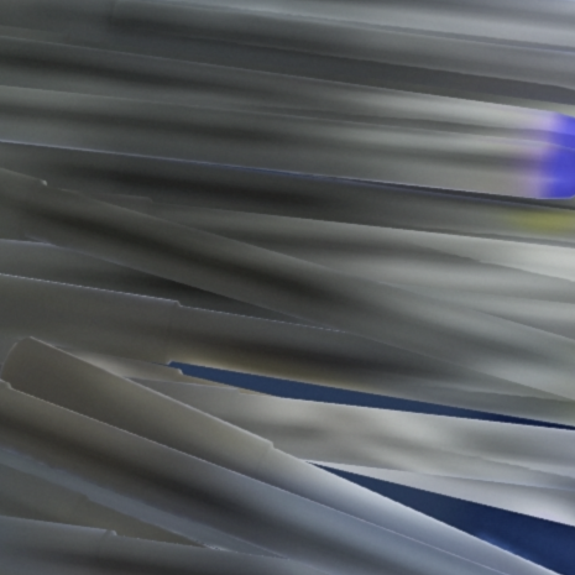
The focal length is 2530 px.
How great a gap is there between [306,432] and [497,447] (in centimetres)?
2.9

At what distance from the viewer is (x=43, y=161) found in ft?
1.35

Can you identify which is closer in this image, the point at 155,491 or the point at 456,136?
the point at 155,491

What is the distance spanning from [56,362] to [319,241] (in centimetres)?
4.8

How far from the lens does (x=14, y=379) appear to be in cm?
38.1

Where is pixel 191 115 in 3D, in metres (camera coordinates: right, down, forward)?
(-0.015, -0.027, 0.401)

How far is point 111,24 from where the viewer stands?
420 mm

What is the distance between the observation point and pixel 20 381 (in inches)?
14.98

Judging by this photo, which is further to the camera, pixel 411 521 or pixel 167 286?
pixel 167 286

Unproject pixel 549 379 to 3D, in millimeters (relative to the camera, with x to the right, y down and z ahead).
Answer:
(39, 14, 375)

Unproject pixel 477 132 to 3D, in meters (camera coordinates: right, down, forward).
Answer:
(0.030, -0.024, 0.399)

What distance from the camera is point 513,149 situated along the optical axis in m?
0.39

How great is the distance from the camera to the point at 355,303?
0.38m

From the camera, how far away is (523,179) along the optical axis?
390 millimetres

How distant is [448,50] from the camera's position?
41.2cm

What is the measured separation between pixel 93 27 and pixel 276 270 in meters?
0.06

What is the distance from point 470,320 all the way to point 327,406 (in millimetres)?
26

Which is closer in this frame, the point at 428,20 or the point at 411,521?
the point at 411,521

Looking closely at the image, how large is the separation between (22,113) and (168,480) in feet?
0.24

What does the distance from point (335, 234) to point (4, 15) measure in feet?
0.23

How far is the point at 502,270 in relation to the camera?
0.40 metres
